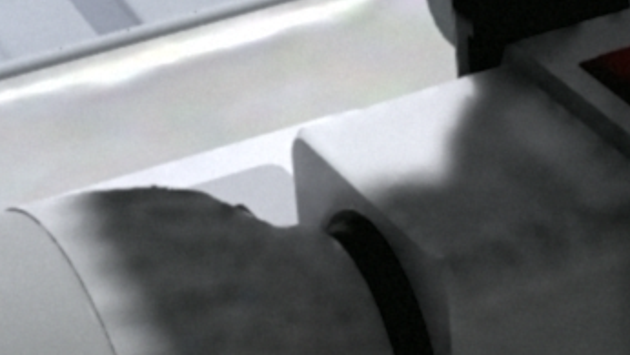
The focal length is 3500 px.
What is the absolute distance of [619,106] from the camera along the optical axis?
375 mm

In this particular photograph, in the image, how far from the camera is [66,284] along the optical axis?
1.138ft

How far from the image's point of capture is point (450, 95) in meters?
0.385

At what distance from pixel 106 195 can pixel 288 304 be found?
23mm

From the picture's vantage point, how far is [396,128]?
0.380 metres

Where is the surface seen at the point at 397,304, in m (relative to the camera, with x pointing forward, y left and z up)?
(0.365, -0.009, -0.013)

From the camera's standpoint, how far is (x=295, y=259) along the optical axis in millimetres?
361

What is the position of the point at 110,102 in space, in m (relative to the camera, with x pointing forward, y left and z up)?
(0.627, 0.037, 0.013)

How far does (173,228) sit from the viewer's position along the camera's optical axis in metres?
0.356

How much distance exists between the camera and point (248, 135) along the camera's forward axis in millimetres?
610

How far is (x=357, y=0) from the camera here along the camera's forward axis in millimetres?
655

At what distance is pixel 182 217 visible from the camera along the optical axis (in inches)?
14.08

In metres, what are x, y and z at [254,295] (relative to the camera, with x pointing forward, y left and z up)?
(0.352, 0.006, -0.012)
